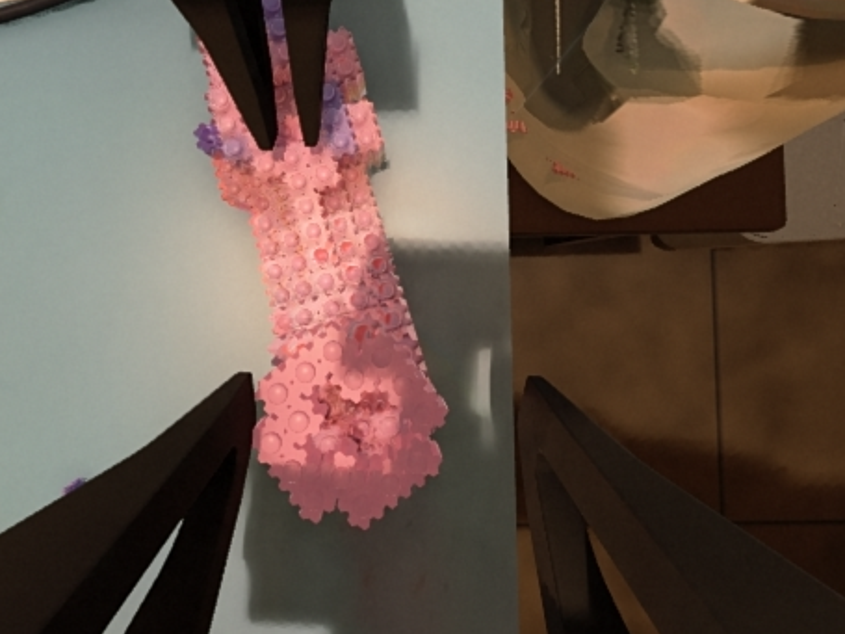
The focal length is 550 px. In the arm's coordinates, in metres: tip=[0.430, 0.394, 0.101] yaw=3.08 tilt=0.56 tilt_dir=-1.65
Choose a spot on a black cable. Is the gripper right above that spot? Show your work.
Black cable: at (10, 15)
Going straight down, the gripper lands at: (385, 370)
Gap right in the image ~ -0.135 m
Gap up in the image ~ 0.109 m
Image right, in the arm's axes = (cos(yaw), sin(yaw)) = (cos(3.08), sin(3.08)) = (-0.998, 0.062)
Image up, in the arm's axes = (-sin(yaw), cos(yaw)) = (-0.062, -0.998)
Move = gap right * image right + gap up * image up = -0.135 * (-0.998, 0.062) + 0.109 * (-0.062, -0.998) = (0.128, -0.117) m
Goal = tip + move = (0.430, 0.394) + (0.128, -0.117) = (0.558, 0.277) m
Length of the move = sqrt(0.128**2 + (-0.117)**2) = 0.173 m
Lined up (within 0.02 m)? 0.173 >= 0.02, so no
